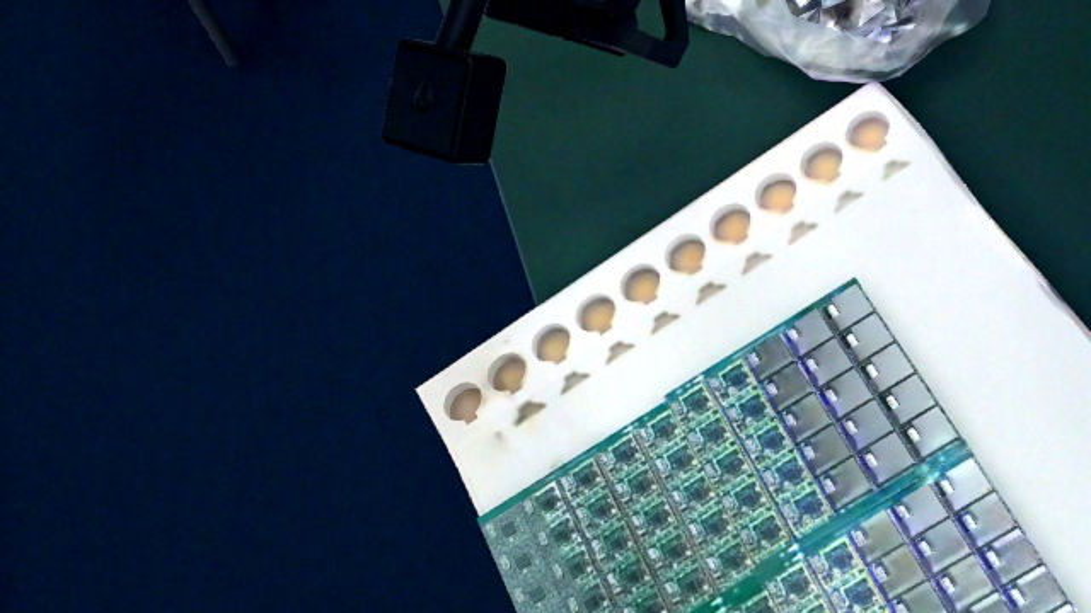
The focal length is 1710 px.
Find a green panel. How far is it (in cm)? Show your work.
Location: (808, 470)
Edge pixels: (707, 484), (912, 362)
Apparent size = sqrt((912 - 707)^2 + (484 - 362)^2) = 239 px
Actual size ≈ 10.9 cm
Depth = focal length * actual size / apparent size = 1710 * 10.9 / 239 = 78.0 cm
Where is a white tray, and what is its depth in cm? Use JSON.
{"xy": [507, 366], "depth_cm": 88.8}
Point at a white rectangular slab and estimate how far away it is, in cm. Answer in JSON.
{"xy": [989, 380], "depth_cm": 75.9}
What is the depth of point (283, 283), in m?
2.041
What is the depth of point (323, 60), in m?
2.203
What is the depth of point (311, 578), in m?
1.815
